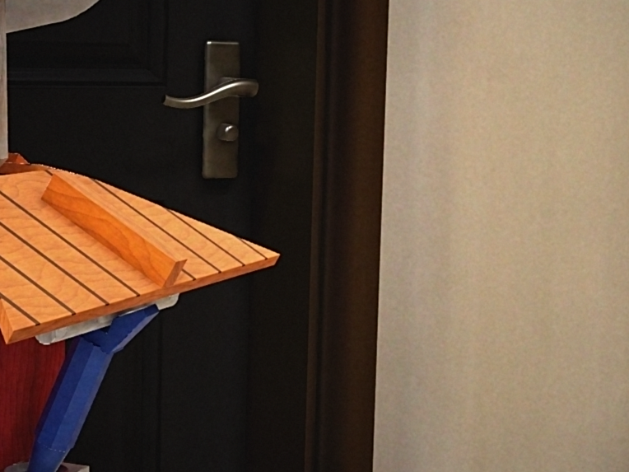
Which is further off, point (178,432) or the strut at pixel (89,357)?
=> Point (178,432).
Which one is deeper in the image, point (4,198) or point (552,8)?
=> Point (552,8).
Less than 3 m between the lens and point (591,289)?
=> Yes.
point (612,231) or point (52,73) nearer to camera
=> Point (52,73).
Where along the depth axis is point (506,119), counting from the camera? Report lengths in m.
=> 1.95 m.
